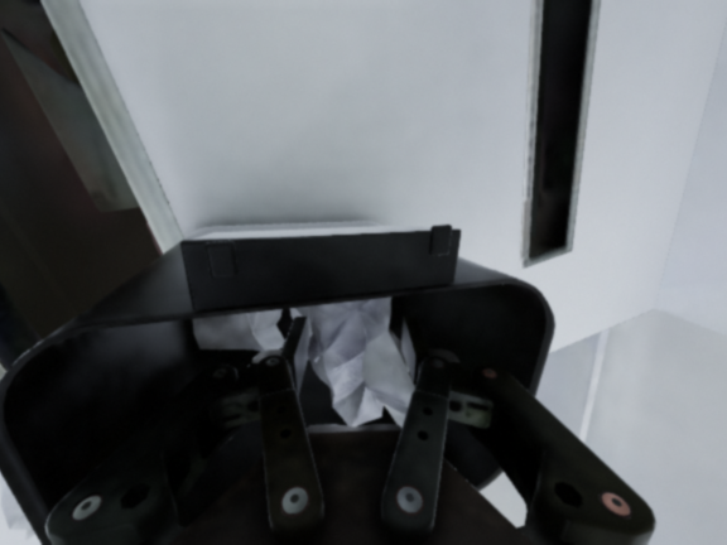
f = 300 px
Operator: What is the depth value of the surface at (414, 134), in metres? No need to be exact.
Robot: 0.25 m
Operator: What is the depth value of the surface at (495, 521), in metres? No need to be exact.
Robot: 0.07 m
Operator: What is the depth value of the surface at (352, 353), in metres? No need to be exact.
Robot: 0.14 m
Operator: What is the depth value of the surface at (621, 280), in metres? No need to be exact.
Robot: 0.41 m
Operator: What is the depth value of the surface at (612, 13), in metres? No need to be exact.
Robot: 0.27 m
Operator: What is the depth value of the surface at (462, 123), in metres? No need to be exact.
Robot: 0.26 m
